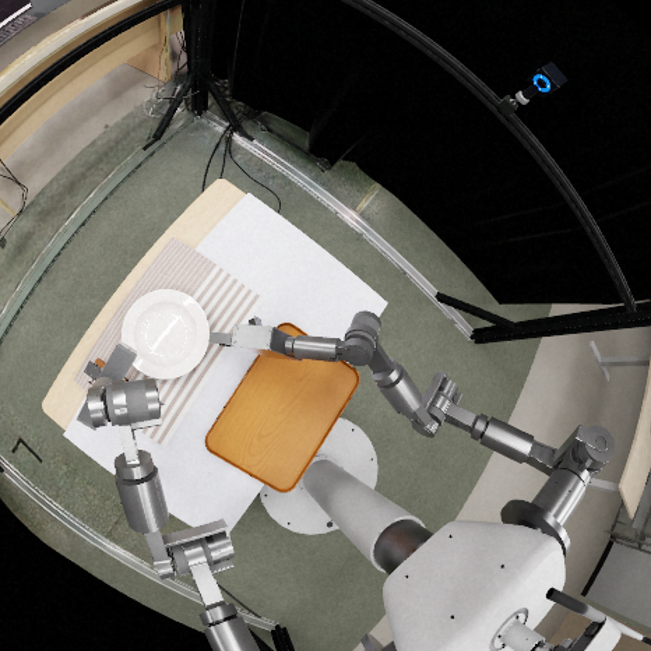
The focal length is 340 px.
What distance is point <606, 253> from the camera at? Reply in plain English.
That's 86.8 centimeters.

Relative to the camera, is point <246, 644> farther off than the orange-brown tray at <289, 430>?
no

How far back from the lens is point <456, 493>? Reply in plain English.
Looks like 175.7 centimeters.

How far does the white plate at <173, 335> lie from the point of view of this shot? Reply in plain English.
Roughly 73.8 centimeters from the viewpoint.

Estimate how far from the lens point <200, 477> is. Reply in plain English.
71.6 centimeters, roughly.

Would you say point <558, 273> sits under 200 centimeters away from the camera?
yes

